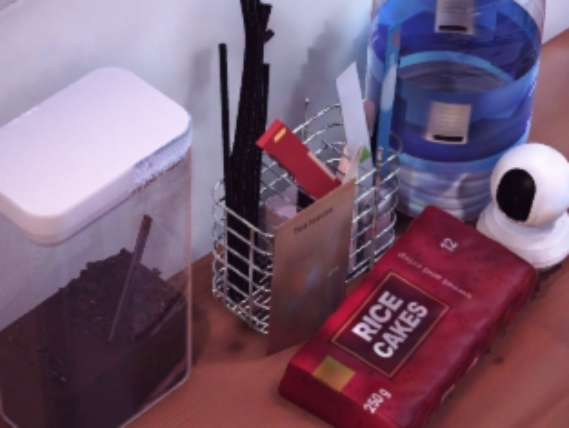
The z-distance from the camera to the clear container at 106,308 is 1.55 m.
The z-distance from the camera to pixel 326,396 is 1.66 m.
The z-distance from the camera to the brown paper packet at 302,257 is 1.67 m.
The z-distance from the camera to the long narrow red packet at 308,172 is 1.67 m.
The z-distance from the camera to pixel 524,366 is 1.73 m.
The z-distance from the camera to pixel 237,354 is 1.73 m.
As far as I can tell, pixel 355,99 is 1.69 m from the camera.
